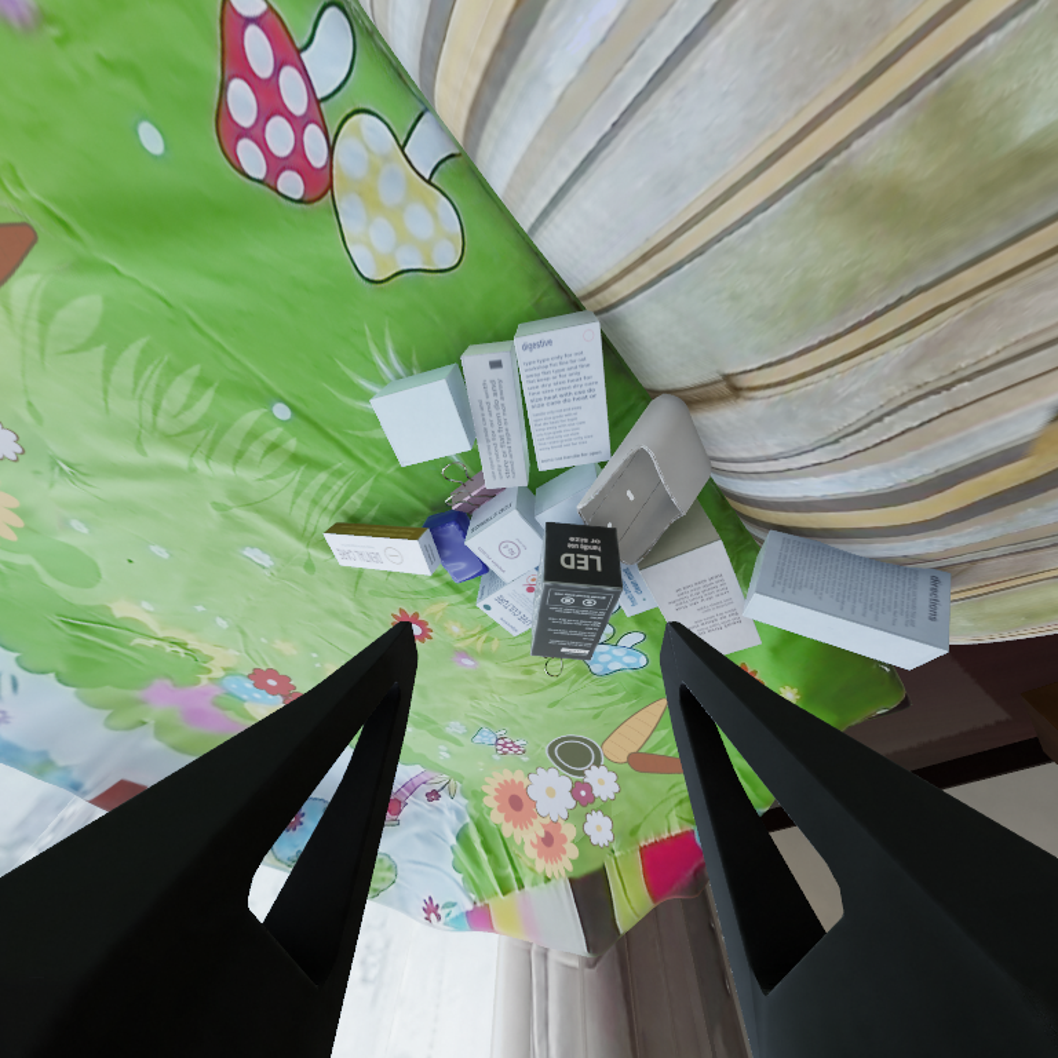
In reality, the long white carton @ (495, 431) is 1.1 in wide.
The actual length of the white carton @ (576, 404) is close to 2.8 in.
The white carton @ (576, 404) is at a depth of 7.8 in.
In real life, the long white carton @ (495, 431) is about 3.0 in long.
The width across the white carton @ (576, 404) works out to 1.5 in.
